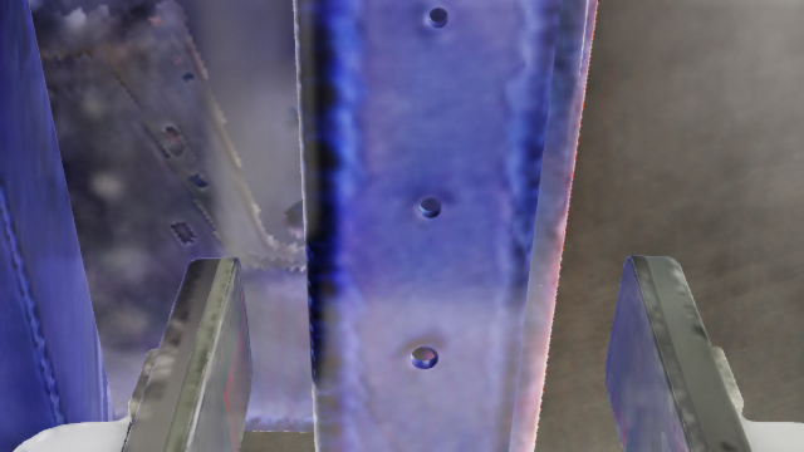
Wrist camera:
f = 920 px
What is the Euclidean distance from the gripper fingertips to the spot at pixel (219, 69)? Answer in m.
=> ~0.076 metres
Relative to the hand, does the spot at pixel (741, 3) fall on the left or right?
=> right
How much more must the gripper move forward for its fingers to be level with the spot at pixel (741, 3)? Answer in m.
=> ~0.068 metres
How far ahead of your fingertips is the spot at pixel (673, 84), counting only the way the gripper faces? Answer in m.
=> ~0.068 metres
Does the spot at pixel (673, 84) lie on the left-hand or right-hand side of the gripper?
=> right
